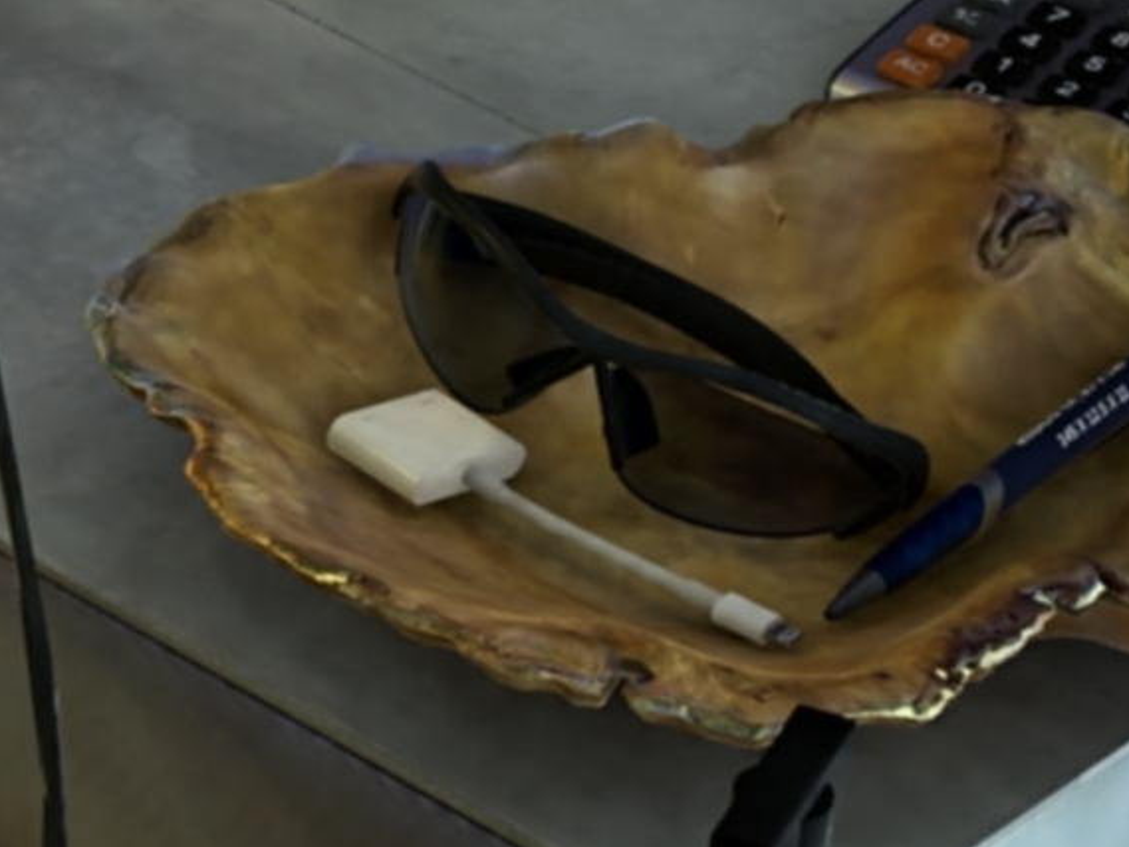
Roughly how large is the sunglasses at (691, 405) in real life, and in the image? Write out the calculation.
Real span: about 12.7 cm
Endpoints: (394, 242), (894, 516)
Span in the image = sqrt((894 - 394)^2 + (516 - 242)^2) = 570 px
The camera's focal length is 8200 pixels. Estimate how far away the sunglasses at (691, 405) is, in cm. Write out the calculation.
Depth = focal length * real span / span in the image = 8200 * 12.7 / 570 = 182.7 cm
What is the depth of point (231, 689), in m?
1.760
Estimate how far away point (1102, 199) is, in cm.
186.9
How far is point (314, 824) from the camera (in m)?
1.757
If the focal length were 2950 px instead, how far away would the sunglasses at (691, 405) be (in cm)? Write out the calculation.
Depth = focal length * real span / span in the image = 2950 * 12.7 / 570 = 65.7 cm
